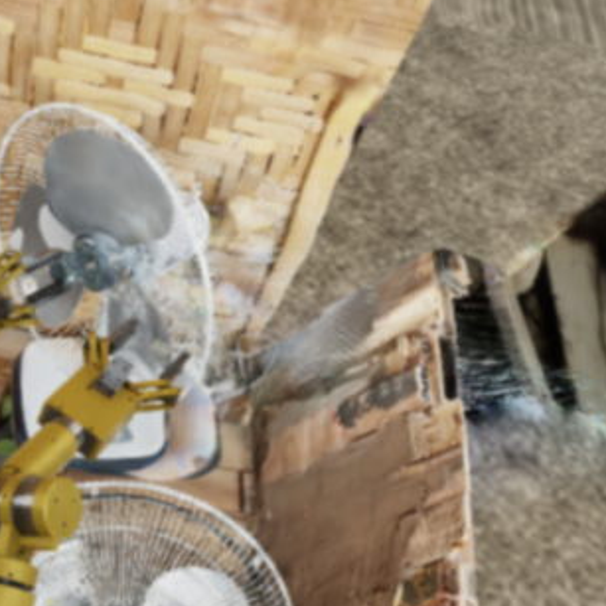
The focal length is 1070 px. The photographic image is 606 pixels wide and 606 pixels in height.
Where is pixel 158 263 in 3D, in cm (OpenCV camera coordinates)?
(-21.7, -5.9, 159.1)

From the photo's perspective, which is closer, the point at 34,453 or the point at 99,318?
the point at 34,453

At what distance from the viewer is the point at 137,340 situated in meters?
1.579

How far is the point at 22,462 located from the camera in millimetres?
1112

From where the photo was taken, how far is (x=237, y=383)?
6.652 ft

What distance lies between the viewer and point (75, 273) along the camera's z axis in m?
1.506

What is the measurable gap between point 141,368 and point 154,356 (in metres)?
0.075

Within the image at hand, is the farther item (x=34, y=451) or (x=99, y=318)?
(x=99, y=318)

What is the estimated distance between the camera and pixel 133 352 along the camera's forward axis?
5.273 ft

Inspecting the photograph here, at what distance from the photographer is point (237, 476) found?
1.897 metres

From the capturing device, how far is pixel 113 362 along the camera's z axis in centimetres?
125.7

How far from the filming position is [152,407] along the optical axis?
1.317 meters

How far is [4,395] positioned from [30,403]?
0.388m

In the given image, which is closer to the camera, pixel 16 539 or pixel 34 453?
pixel 16 539

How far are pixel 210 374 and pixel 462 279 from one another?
514mm

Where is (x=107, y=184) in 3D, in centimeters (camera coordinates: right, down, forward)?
(-27.7, -16.8, 149.4)

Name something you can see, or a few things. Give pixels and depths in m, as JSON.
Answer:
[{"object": "white desk fan", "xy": [154, 253], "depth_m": 1.578}]

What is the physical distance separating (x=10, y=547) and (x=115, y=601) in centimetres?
67.4
